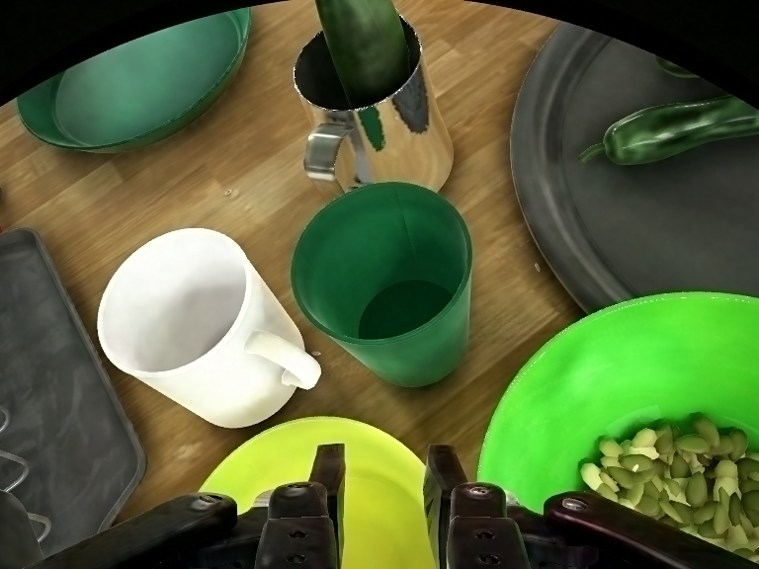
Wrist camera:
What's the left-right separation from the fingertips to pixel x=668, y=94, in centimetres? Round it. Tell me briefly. 16 cm right or so.
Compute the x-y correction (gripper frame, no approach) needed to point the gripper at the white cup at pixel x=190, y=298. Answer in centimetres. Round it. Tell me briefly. It's 10 cm left and 4 cm up.
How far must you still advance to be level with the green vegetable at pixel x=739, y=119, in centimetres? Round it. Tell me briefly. Still 16 cm.
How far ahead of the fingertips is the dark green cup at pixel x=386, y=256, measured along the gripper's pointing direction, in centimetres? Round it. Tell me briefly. That'd be 15 cm.
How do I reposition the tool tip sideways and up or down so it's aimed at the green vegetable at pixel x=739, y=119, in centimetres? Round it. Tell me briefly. Go 18 cm right and 13 cm up.
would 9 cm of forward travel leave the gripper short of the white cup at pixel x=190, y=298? yes
